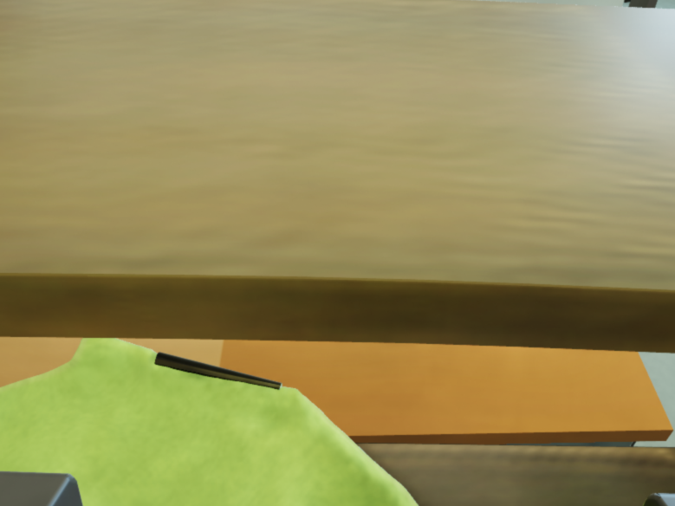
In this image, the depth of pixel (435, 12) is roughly 18.7cm.
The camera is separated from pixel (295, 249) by 10.6cm.
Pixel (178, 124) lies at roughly 13.5cm from the camera.
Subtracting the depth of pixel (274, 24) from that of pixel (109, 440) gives 4.1cm.
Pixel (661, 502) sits 4.8cm from the camera.
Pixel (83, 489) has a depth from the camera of 20.5cm.
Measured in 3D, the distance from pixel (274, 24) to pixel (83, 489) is 15.5cm.
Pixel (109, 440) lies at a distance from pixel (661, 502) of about 20.2cm.
